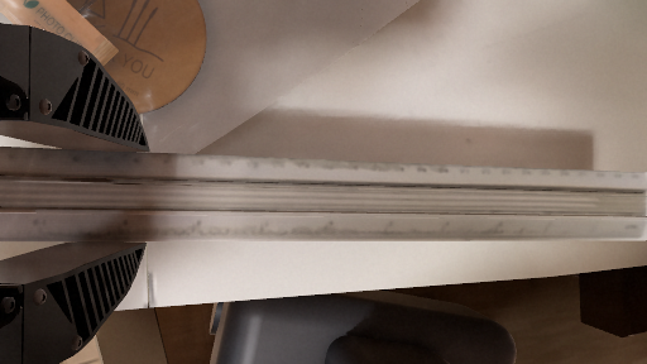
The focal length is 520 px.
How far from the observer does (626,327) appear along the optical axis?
627mm

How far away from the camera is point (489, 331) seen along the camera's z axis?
823mm

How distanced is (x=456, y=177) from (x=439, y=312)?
66.1 centimetres

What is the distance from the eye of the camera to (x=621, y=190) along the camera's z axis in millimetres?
235

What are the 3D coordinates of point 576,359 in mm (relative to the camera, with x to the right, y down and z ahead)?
(555, 389, 1132)

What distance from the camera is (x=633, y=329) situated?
62.4cm

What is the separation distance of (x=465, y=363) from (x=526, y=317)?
1.235ft

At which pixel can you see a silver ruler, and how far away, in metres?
(296,190), 0.196 metres

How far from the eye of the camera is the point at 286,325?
2.419 feet

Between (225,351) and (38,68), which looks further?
(225,351)

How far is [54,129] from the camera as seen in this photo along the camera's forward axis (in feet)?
0.444

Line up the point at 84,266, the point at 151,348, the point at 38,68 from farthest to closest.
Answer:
the point at 151,348 > the point at 84,266 > the point at 38,68

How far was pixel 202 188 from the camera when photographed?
187 millimetres

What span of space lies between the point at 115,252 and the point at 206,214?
0.036 metres

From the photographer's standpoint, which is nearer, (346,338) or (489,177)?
(489,177)

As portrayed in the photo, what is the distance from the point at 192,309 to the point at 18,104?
897mm

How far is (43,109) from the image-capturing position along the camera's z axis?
123mm

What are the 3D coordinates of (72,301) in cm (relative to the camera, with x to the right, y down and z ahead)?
(-6.9, 3.3, 14.2)
